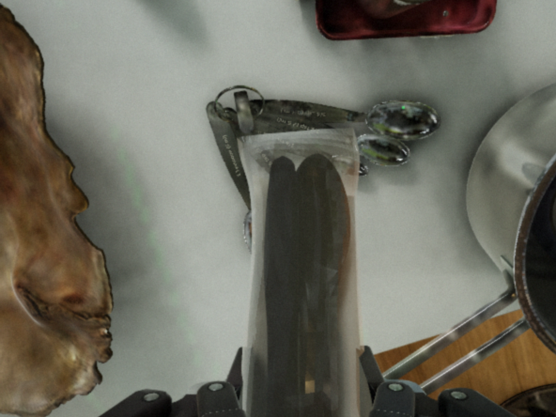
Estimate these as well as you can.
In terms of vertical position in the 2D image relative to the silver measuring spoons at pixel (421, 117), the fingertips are further down.
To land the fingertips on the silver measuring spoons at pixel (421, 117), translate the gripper 8.1 cm right, 12.5 cm up and 11.3 cm forward.
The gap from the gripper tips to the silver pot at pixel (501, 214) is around 14.3 cm.
